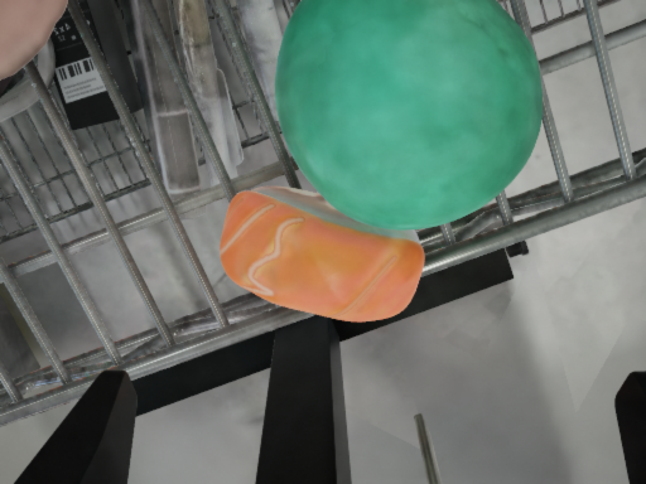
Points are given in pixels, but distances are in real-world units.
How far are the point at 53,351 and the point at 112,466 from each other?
13.0 centimetres

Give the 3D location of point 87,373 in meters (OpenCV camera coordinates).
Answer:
(-0.084, 0.047, 0.226)

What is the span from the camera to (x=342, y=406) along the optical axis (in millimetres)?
721

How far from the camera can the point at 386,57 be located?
0.431ft

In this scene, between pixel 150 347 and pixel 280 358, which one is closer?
pixel 150 347

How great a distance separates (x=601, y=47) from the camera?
0.186 meters

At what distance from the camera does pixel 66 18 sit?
622 millimetres

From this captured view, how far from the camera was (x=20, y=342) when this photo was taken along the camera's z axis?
99.9 centimetres

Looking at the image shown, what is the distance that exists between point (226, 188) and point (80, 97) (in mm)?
515

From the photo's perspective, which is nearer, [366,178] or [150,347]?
[366,178]

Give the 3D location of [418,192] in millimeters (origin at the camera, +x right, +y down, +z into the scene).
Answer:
(21, -11, 141)

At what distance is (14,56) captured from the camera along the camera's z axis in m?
0.135

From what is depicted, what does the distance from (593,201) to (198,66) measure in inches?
23.10

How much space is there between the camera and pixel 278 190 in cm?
19.0

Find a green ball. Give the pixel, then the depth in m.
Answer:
[369,143], 0.136 m

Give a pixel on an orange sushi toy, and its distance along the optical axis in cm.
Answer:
[275, 237], 17.5 cm

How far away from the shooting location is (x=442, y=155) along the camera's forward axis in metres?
0.135

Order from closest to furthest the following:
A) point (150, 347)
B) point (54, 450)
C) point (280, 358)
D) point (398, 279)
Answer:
point (54, 450)
point (398, 279)
point (150, 347)
point (280, 358)

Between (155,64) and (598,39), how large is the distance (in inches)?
23.30
